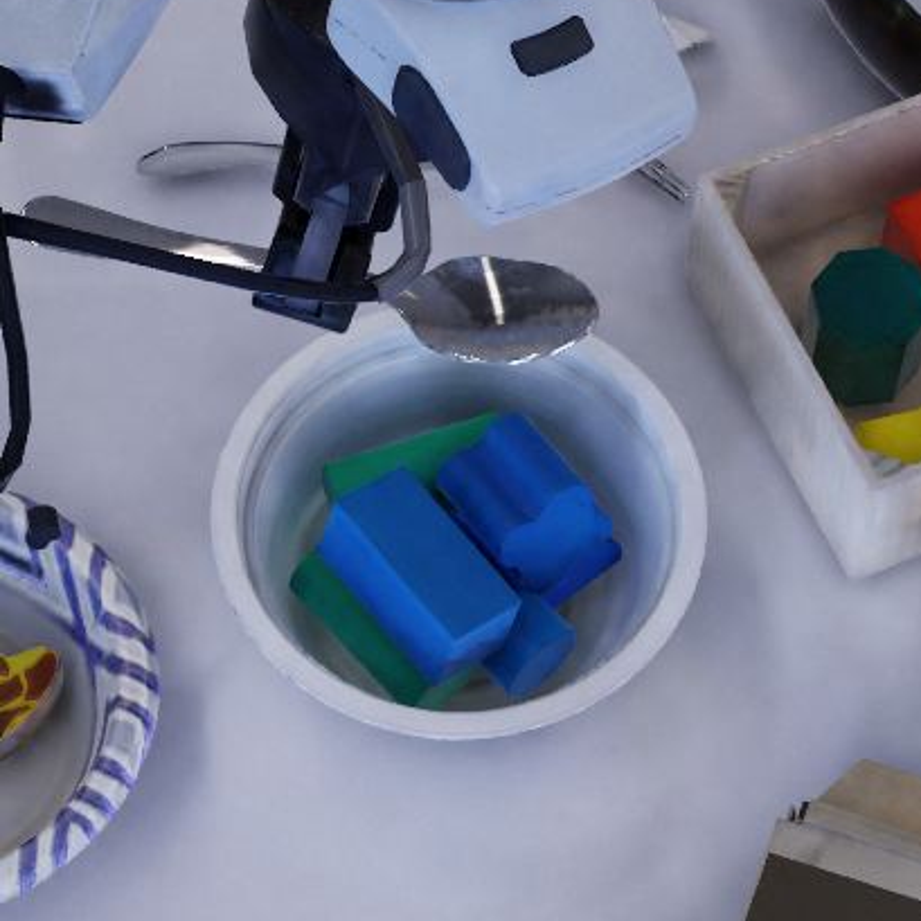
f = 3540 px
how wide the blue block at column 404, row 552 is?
39 mm
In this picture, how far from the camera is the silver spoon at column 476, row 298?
1070 mm
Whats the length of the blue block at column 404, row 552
66 mm
